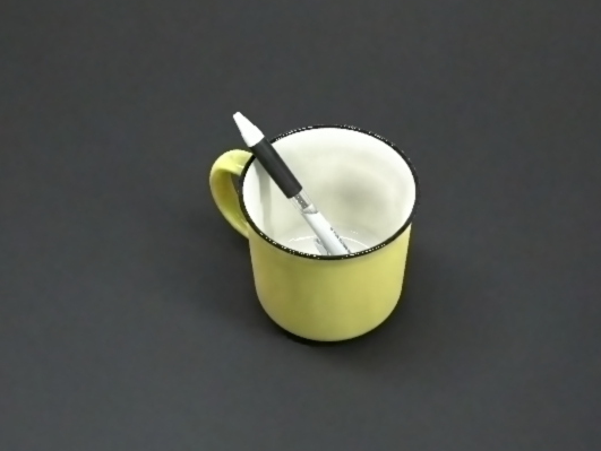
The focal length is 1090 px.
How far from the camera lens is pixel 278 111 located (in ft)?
2.424

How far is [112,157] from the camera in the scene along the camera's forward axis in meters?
0.713

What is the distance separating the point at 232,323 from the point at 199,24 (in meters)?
0.274

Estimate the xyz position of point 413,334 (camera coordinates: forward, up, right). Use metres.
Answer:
(0.616, -0.061, 0.064)

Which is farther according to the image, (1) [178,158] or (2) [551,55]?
(2) [551,55]

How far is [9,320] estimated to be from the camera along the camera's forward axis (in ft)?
2.059

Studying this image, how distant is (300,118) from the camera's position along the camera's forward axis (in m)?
0.734

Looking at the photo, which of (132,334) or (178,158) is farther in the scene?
(178,158)

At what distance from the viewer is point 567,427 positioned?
1.883 ft

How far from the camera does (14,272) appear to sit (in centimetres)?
65.1

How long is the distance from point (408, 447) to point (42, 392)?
0.658 feet

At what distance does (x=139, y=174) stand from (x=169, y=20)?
157mm

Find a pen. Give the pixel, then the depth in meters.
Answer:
[273, 164], 0.580 meters

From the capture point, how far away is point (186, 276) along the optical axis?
64.6cm

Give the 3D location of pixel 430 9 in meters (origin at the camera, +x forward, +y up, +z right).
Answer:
(0.808, 0.160, 0.096)

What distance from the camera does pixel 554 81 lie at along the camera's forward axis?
0.752 m

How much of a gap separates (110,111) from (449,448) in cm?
33.3

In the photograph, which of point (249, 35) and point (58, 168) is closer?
point (58, 168)
